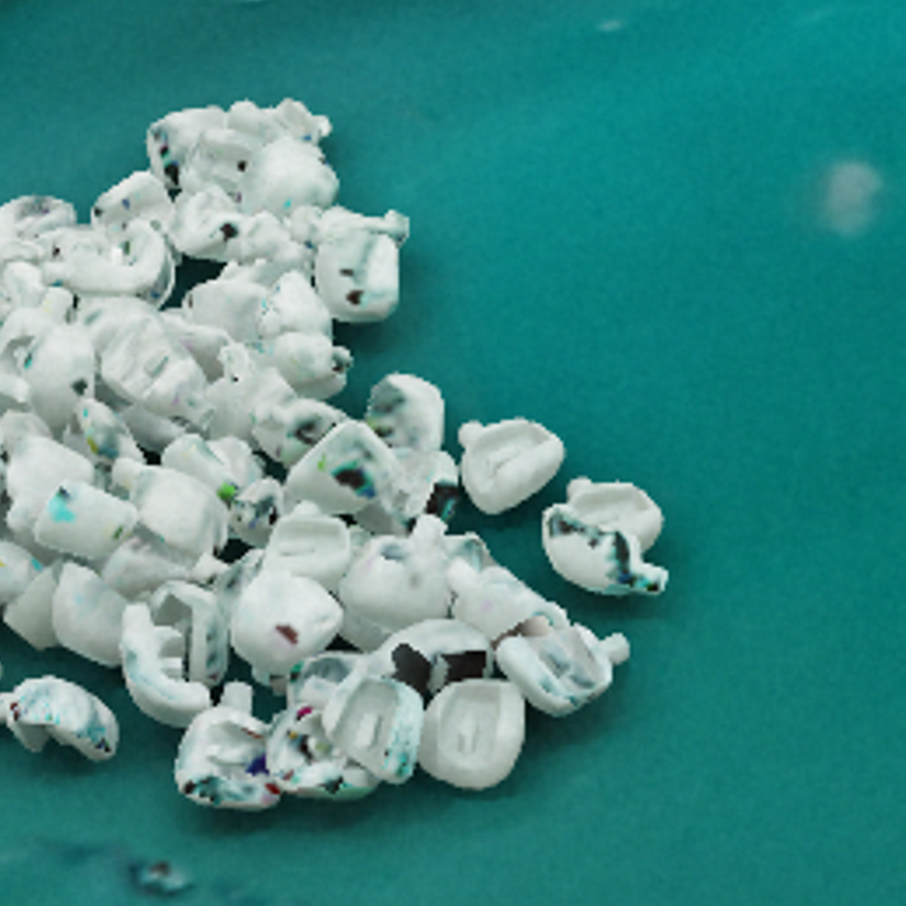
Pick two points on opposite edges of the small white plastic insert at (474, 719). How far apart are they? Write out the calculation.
Real span ≈ 1.3 cm
Edges: (463, 786), (481, 679)
Span in pixels = √((481 − 463)² + (786 − 679)²) = 109 px
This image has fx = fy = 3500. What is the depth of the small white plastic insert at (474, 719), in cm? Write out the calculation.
Depth = focal length × real span / span in pixels = 3500 × 1.3 / 109 = 41.7 cm
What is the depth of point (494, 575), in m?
0.394
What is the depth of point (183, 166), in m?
0.471
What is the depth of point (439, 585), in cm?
39.5
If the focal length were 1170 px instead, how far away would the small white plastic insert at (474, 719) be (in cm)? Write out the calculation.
Depth = focal length × real span / span in pixels = 1170 × 1.3 / 109 = 14.0 cm
